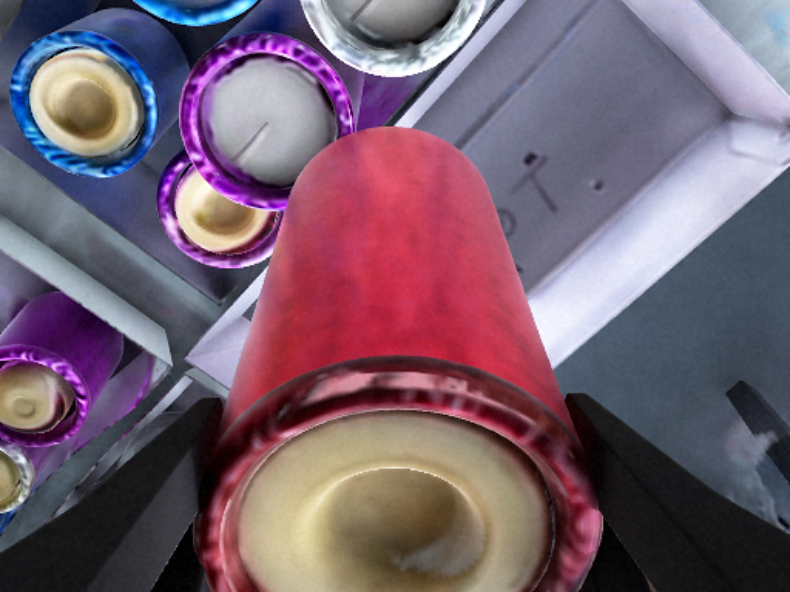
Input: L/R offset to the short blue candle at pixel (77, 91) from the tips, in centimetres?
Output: 10.9 centimetres to the left
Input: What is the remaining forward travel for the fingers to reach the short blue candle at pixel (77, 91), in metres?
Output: 0.189 metres
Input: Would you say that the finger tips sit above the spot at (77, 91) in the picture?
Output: no
